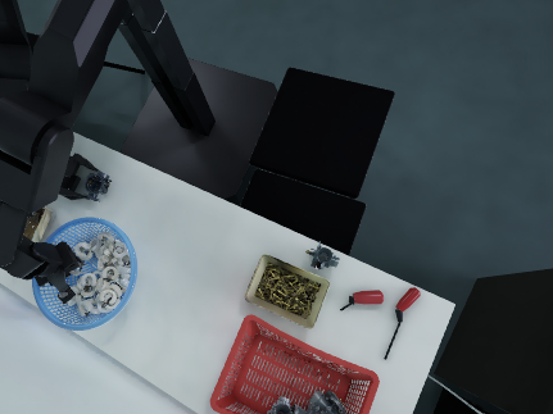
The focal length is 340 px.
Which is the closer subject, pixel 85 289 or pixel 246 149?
pixel 85 289

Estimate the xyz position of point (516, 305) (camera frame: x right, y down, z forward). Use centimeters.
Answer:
(74.8, 31.4, 120.4)

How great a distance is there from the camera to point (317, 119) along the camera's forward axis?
1340 millimetres

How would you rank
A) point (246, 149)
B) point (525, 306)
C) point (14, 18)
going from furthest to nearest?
point (246, 149), point (525, 306), point (14, 18)

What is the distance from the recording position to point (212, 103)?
156.8 centimetres

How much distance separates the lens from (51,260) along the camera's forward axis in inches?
27.37

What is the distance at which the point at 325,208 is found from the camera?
1.248 metres

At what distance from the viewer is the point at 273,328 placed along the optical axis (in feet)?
2.512

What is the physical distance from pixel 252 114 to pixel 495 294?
3.812ft

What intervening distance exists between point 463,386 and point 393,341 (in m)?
0.621

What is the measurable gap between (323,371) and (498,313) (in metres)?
0.787

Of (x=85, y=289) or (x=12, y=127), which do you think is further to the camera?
(x=85, y=289)

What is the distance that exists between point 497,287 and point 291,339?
97.5 cm

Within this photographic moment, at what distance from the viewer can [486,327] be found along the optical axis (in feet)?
4.242

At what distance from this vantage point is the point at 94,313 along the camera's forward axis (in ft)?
2.698

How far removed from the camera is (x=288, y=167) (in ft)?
4.251

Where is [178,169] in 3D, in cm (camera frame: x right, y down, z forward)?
(-43.5, -16.6, 148.9)
